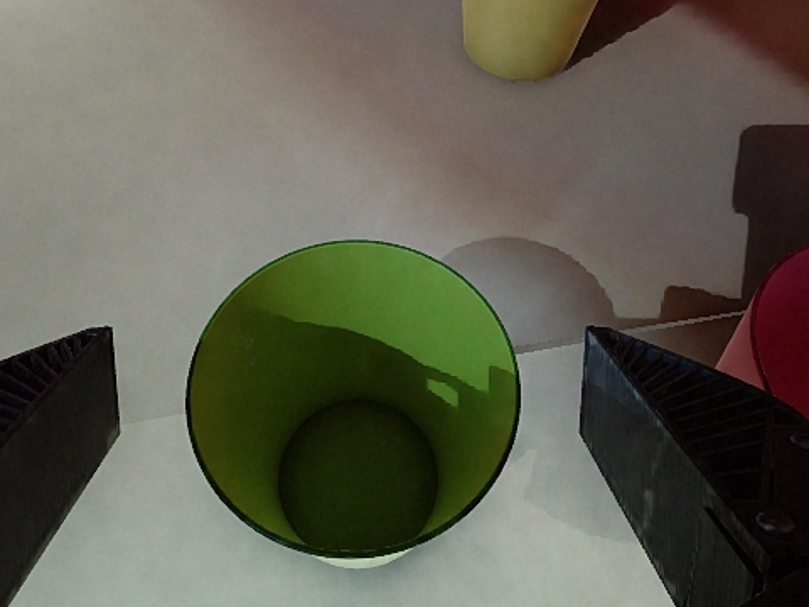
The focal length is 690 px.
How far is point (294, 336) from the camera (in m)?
0.197
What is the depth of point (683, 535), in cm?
10.4
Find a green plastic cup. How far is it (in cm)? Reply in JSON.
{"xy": [297, 424], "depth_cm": 22.7}
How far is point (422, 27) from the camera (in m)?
0.353
